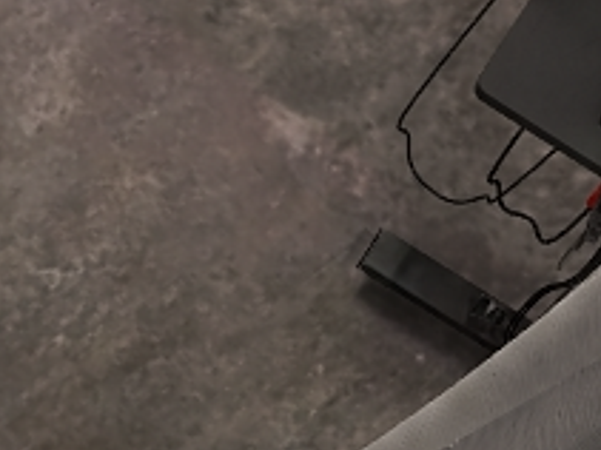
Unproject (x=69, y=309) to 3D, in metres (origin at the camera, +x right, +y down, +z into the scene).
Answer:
(-0.332, 0.121, 2.849)

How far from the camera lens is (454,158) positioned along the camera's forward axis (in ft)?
10.052

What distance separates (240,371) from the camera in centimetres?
286.2

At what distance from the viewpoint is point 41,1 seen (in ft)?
9.945

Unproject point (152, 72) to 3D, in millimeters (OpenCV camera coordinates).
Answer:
(-226, -232, 3021)

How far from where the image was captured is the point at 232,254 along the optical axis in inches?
115.35

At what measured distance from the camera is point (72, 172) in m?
2.932

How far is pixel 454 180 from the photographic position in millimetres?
3049

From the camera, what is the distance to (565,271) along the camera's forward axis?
3.025 m

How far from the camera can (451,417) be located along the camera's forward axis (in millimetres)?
1855

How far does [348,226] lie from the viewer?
117.49 inches

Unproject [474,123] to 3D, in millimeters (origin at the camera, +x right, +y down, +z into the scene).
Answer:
(272, -158, 3094)

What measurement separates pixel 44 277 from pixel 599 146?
0.979 meters
